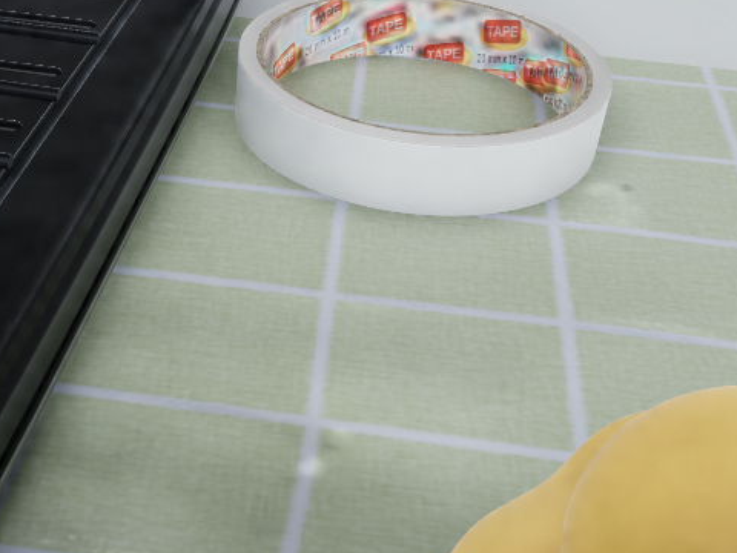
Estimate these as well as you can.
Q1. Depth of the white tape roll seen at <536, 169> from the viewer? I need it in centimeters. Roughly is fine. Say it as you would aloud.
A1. Twenty-seven centimetres

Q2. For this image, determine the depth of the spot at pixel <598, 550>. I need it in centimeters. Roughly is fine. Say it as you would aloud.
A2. Nine centimetres

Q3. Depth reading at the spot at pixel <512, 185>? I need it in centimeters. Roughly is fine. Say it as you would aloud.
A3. Twenty-seven centimetres

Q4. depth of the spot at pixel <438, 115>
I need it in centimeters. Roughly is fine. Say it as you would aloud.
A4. Thirty-one centimetres

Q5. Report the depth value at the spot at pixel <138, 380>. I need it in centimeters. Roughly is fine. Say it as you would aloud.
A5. Twenty-one centimetres

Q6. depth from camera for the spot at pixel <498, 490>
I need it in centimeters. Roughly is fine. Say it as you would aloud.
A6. Twenty centimetres

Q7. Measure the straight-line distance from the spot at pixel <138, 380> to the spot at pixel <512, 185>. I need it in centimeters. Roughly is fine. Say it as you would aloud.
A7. Ten centimetres

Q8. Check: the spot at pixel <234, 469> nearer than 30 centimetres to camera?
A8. Yes

